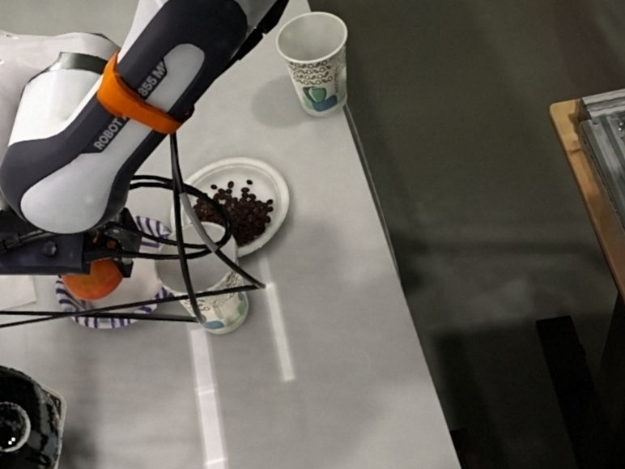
Query: Q: distance between the white plate at <277, 186> and the paper cup at <306, 43> in centimeters? Digits only.
Result: 19.8
Query: To grasp the paper cup at <306, 43>, what opening width is needed in centimeters? Digits only.
Result: 7.6
Query: If I'm looking through this camera, how far away is the paper cup at <306, 43> in centimeters? Digits only.
Result: 106.3
Query: How long is the paper cup at <306, 43> please in centimeters? Digits only.
Result: 13.3
Query: Estimate the camera's range to the white plate at <277, 186>. In centimeters, please. Digits only.
Result: 100.8
